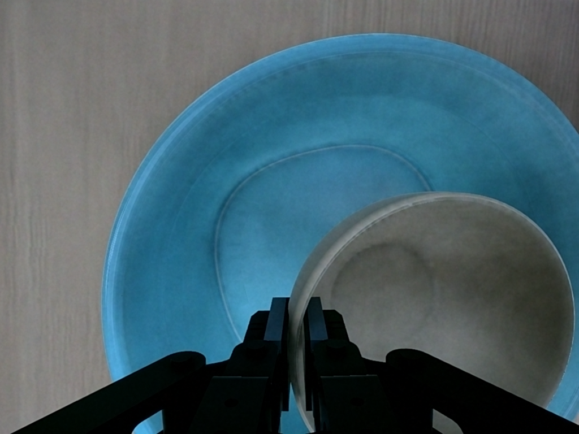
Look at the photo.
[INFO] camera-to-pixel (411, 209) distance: 0.16 m
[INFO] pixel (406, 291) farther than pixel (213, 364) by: 0.07 m
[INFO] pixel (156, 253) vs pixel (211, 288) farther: pixel (211, 288)
